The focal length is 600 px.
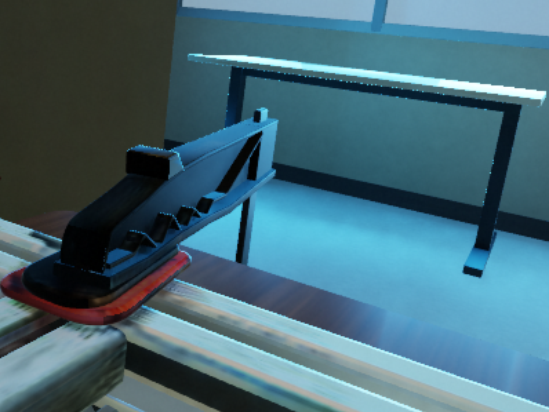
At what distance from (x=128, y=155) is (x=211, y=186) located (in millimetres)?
68

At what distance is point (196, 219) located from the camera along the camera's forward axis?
226 millimetres

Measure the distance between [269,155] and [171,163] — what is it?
14.4 cm

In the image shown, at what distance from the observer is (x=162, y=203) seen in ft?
0.66

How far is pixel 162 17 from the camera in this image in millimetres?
476

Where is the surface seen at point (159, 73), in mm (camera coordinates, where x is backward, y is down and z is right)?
(-492, -112, -98)

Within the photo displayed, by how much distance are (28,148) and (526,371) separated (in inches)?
11.81

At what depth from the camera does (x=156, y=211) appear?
7.84 inches

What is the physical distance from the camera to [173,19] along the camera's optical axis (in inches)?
19.35

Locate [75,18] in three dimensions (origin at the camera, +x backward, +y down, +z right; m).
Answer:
(-0.384, -0.127, -0.135)

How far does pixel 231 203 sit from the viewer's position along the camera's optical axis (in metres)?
0.27

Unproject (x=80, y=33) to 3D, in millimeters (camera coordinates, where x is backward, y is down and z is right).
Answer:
(-392, -119, -134)

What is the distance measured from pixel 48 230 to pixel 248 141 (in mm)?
125

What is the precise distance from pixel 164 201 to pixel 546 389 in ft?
0.53

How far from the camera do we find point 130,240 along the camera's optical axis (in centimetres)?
17.8

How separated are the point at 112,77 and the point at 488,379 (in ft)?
1.05

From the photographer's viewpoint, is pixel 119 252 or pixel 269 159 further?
pixel 269 159

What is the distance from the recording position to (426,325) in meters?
0.28

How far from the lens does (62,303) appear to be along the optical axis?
0.15 metres
